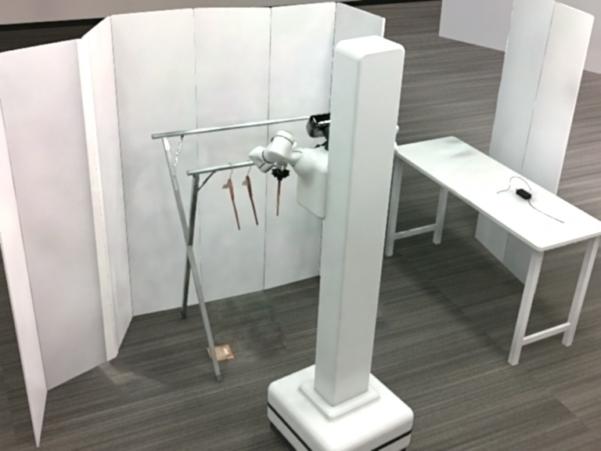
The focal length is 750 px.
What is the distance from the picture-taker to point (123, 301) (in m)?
4.334

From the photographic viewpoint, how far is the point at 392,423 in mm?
3444

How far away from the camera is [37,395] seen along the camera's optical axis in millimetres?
3697

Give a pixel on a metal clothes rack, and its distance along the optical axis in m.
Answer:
[188,240], 3.945 m

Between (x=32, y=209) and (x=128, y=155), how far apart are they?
0.738 meters

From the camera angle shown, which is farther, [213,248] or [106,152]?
[213,248]

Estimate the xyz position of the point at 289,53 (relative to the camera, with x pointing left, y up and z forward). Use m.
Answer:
(0.063, 0.952, 4.174)

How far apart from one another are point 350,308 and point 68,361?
5.560 feet

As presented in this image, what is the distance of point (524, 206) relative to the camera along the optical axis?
4292 mm

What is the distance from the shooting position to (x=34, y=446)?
363.7 cm

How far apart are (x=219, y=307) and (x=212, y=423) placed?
100.6 cm

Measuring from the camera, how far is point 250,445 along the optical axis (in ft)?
12.152

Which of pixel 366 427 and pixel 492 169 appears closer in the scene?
pixel 366 427

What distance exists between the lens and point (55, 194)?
355.5 cm

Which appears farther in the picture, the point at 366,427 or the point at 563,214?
the point at 563,214

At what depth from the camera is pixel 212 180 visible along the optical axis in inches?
172.41

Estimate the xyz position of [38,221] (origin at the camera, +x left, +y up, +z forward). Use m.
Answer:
(1.233, 0.020, 3.547)

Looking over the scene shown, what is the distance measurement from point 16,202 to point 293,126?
1.664m
